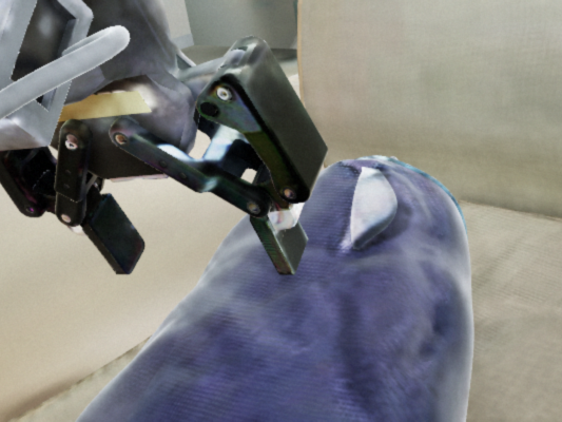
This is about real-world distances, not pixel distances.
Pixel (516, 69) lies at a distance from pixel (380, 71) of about 158 mm.
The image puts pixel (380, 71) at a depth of 802 mm.
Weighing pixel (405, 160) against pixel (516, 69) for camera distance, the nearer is pixel (516, 69).
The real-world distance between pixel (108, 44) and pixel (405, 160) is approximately 754 mm.
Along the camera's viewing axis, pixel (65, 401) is 685 mm out.
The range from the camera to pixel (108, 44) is 125 mm.
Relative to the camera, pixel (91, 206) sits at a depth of 338 mm.
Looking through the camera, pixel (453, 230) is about 490 mm away.
